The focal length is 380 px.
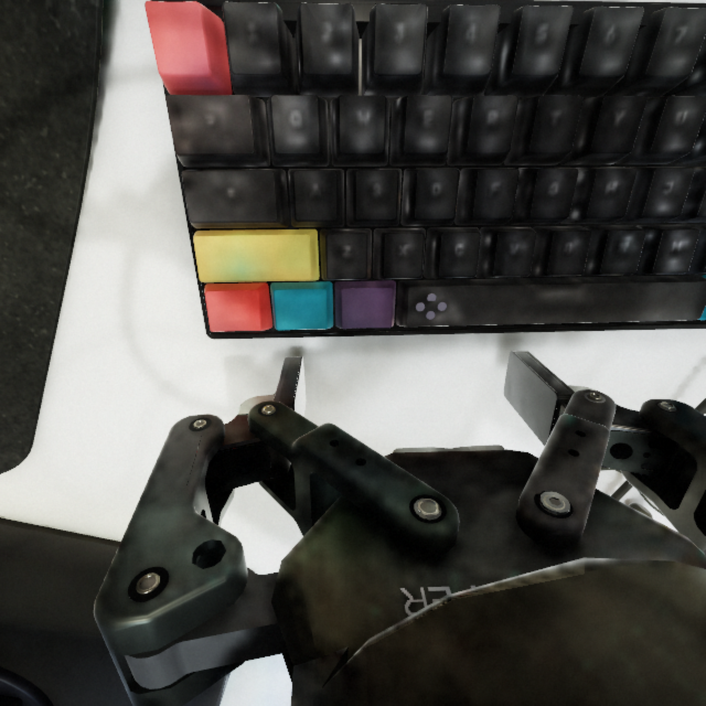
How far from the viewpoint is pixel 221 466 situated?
107mm

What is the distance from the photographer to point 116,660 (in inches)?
2.47

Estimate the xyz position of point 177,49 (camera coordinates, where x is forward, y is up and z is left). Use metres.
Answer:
(0.099, 0.079, 0.046)

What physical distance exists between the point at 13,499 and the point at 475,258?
0.253 meters

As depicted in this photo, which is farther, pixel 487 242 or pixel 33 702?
pixel 33 702

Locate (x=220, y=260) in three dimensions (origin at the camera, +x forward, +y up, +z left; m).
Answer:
(0.127, 0.031, 0.044)

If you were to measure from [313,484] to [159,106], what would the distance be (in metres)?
0.140

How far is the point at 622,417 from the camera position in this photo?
116mm

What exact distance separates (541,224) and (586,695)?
0.139 metres

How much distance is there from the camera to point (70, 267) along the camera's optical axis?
0.155m

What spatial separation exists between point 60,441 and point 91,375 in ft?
0.140

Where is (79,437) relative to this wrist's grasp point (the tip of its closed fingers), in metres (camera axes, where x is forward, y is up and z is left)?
(0.012, -0.037, 0.155)

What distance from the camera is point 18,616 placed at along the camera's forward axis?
0.210m

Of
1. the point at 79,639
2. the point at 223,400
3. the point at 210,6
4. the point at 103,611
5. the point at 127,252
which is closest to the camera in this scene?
the point at 103,611

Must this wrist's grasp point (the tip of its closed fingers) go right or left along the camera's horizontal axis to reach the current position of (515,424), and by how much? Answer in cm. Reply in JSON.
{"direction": "right", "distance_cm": 6.1}

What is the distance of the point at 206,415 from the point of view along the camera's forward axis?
4.34 inches

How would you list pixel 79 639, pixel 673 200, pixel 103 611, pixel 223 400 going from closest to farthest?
pixel 103 611
pixel 673 200
pixel 223 400
pixel 79 639

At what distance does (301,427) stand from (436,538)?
4.8 centimetres

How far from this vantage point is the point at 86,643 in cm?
22.0

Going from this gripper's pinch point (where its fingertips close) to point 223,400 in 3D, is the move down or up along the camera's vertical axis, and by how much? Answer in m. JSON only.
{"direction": "down", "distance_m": 0.019}

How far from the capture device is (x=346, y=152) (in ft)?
0.372

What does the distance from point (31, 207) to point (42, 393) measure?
81mm

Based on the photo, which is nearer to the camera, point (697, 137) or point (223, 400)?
point (697, 137)

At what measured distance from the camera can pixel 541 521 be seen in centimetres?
7.1

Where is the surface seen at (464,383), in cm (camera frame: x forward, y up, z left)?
(18.3, -1.5, -5.4)

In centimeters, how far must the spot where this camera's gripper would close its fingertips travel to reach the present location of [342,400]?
3.5
